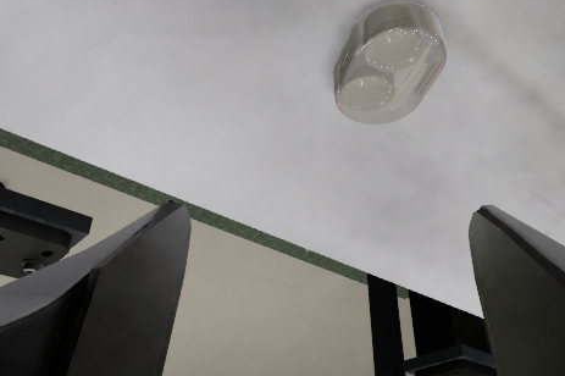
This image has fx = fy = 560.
### What forward distance along the gripper's pointing direction separates the fingertips from point (14, 220)? (Unit: inches) Tell me briefly.
3.9 in in the pointing direction.

### How far do I need to slide sideways to line up with point (14, 220)? (Unit: inches) Tell me briefly.
7.2 in to the left or so.

### In the direction the gripper is pointing, how far off is point (55, 242)? (Unit: inches) Tell me briefly.
3.8 in ahead.

### State the lateral offset of point (55, 242) with respect to the gripper tips. (Unit: inches) Tell me briefly.
Approximately 6.5 in to the left.

### How should I move, left or right, to get my gripper in line with point (20, 250)? Tell me briefly.
Looks like left.

### Distance the end effector must still advance to come level with point (20, 250)? (Unit: inches) Tell me briefly.
Approximately 3.7 in.

